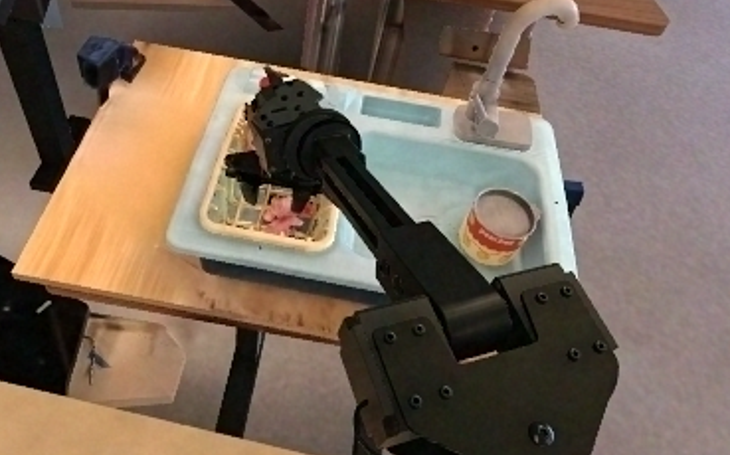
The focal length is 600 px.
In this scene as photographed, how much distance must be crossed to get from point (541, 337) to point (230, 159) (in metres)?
0.367

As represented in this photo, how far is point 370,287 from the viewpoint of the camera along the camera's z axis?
561 millimetres

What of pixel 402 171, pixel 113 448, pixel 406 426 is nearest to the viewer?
pixel 406 426

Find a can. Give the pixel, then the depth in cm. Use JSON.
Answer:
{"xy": [481, 238], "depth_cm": 63.3}

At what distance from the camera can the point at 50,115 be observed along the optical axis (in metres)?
1.335

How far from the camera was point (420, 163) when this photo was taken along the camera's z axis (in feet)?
2.300

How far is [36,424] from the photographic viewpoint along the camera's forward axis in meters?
0.533

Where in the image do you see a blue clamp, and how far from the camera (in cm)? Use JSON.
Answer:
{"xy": [105, 52], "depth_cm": 68.5}

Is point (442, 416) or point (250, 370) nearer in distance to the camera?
point (442, 416)

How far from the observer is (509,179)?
0.709 meters

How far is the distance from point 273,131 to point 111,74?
0.434m

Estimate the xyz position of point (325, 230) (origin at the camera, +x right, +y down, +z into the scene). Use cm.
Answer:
(-3.9, 0.2, 57.2)

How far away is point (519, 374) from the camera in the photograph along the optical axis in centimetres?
23.2

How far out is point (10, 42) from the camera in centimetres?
116.5

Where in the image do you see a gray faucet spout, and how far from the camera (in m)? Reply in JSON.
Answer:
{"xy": [503, 56], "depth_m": 0.618}

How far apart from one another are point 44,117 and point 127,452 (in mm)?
1081

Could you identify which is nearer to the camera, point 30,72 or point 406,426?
point 406,426

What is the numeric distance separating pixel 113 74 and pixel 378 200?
0.529 metres

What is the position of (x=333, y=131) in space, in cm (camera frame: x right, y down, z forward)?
(-2.1, -6.2, 37.9)

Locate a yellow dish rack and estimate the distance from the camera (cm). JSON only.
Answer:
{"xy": [319, 244], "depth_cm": 55.9}

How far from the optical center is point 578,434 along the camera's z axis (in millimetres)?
225
